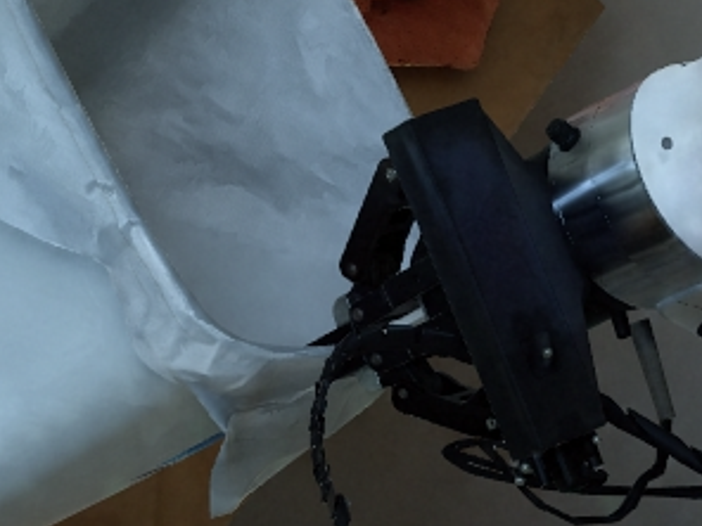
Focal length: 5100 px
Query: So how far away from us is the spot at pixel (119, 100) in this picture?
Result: Its depth is about 234 centimeters.
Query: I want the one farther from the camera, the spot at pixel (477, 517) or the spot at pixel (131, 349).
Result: Looks like the spot at pixel (477, 517).
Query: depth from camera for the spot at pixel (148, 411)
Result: 216 centimeters, roughly.
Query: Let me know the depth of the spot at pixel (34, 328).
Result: I'd estimate 216 centimeters.
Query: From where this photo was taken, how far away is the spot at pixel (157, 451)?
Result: The depth is 222 centimeters.
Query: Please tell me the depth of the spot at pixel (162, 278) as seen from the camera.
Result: The spot at pixel (162, 278) sits about 210 centimeters away.
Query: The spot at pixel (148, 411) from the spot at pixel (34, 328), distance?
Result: It's about 6 centimeters.
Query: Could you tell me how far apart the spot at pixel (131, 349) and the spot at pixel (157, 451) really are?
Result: Around 10 centimeters.
